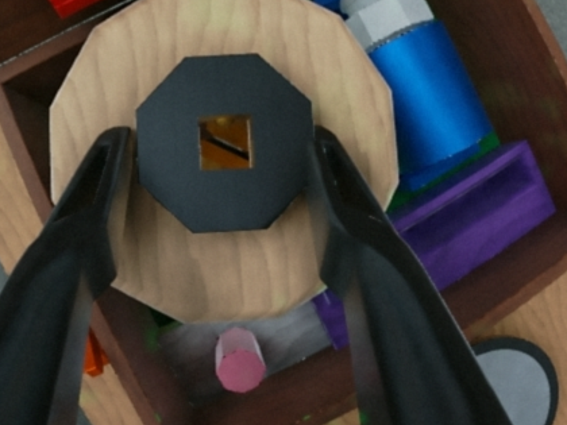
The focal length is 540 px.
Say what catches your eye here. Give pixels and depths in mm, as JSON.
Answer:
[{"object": "pink cylinder", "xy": [243, 352], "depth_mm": 128}]

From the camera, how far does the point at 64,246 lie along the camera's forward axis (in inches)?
2.61

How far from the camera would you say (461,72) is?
13.9 cm

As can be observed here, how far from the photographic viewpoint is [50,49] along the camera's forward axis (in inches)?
4.19

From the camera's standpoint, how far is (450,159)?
0.508ft

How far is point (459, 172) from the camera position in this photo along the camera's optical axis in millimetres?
166

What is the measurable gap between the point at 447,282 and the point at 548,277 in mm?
34

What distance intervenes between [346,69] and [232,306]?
0.048 m

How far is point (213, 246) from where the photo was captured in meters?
0.095

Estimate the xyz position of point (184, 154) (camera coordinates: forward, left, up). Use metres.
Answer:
(0.087, 0.016, 0.010)

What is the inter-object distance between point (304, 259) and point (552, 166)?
3.68 inches

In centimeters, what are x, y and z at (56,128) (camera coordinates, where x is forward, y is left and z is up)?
(9.2, 4.2, 1.5)

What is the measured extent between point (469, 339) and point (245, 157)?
79mm

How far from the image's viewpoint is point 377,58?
137 mm

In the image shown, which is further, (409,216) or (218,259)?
(409,216)

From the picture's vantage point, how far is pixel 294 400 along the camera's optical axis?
12.9 cm
